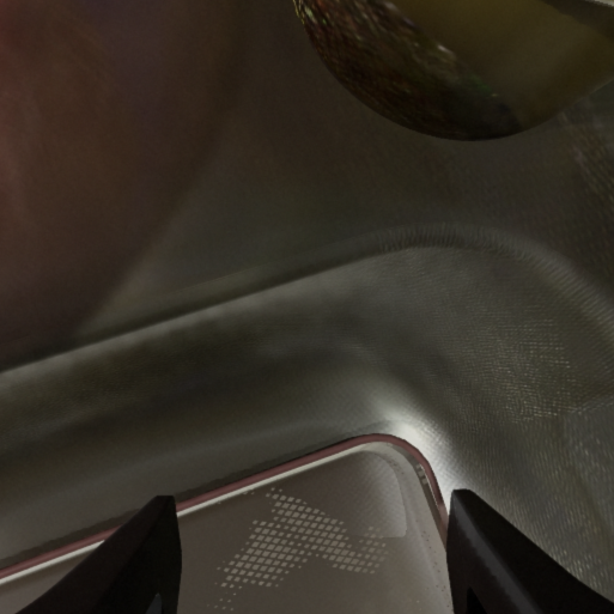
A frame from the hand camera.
Estimate the distance between the camera and the spot at (396, 357).
A. 41.5 centimeters
B. 20.3 centimeters
C. 29.1 centimeters
Answer:
C
distance camera the spot at (551, 593)
A. 7.4 centimeters
B. 4.9 centimeters
C. 3.2 centimeters
D. 2.1 centimeters
Answer:
A
camera to the spot at (290, 307) longer than camera to the spot at (503, 566)?
A. No
B. Yes
Answer:
B
i need the depth for the spot at (81, 506)
A. 43.8 centimeters
B. 29.2 centimeters
C. 19.5 centimeters
D. 65.8 centimeters
Answer:
B
What's the distance to the spot at (545, 441) from the camera position?
A. 85.1 centimeters
B. 13.0 centimeters
C. 24.4 centimeters
D. 45.5 centimeters
Answer:
C
